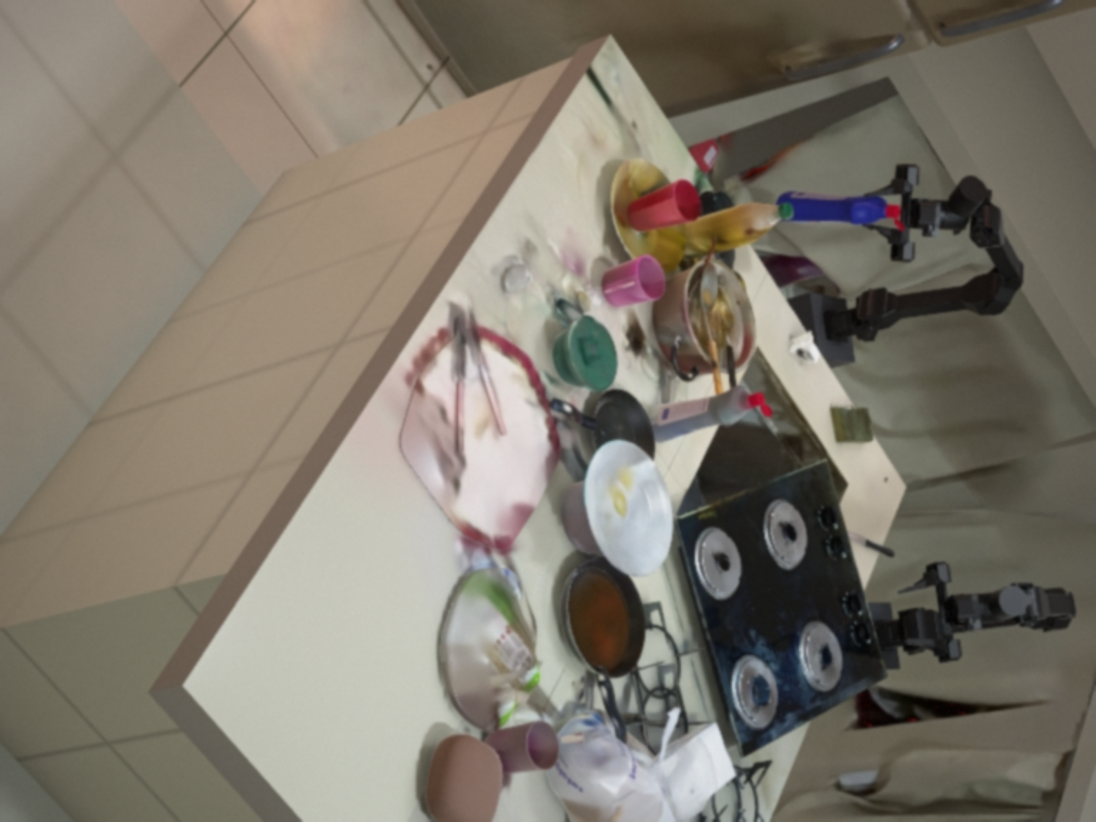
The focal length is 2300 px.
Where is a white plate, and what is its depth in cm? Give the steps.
Position in the image: (634, 548)
Edge pixels: (628, 442), (628, 575)
Size in the image = 575 - 442 = 133 px
Physical size ≈ 24.2 cm
Depth = focal length * physical size / size in the image = 2300 * 24.2 / 133 = 418.5 cm
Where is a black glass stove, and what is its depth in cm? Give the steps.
Position in the image: (787, 578)
Edge pixels: (747, 488), (813, 717)
Size in the image = sqrt((813 - 747)^2 + (717 - 488)^2) = 238 px
Physical size ≈ 46.0 cm
Depth = focal length * physical size / size in the image = 2300 * 46.0 / 238 = 444.5 cm
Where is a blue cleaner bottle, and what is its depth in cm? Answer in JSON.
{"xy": [869, 214], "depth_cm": 440.0}
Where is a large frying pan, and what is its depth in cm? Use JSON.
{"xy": [612, 644], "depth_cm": 408.2}
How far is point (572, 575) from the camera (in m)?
4.001
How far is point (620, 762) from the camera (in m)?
3.842
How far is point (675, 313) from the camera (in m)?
4.344
